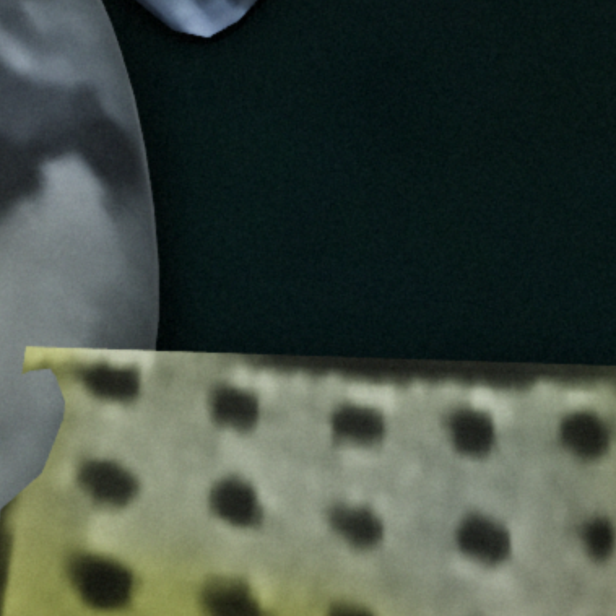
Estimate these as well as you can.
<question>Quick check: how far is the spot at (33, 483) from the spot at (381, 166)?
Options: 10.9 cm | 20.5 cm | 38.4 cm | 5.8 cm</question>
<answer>10.9 cm</answer>
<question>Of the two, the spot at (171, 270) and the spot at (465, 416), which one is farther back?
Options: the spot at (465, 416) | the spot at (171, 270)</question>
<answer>the spot at (171, 270)</answer>
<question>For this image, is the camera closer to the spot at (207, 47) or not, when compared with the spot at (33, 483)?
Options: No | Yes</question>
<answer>No</answer>
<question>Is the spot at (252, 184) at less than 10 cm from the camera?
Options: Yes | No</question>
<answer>No</answer>
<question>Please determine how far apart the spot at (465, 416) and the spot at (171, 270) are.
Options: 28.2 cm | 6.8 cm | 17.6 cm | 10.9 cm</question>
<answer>6.8 cm</answer>
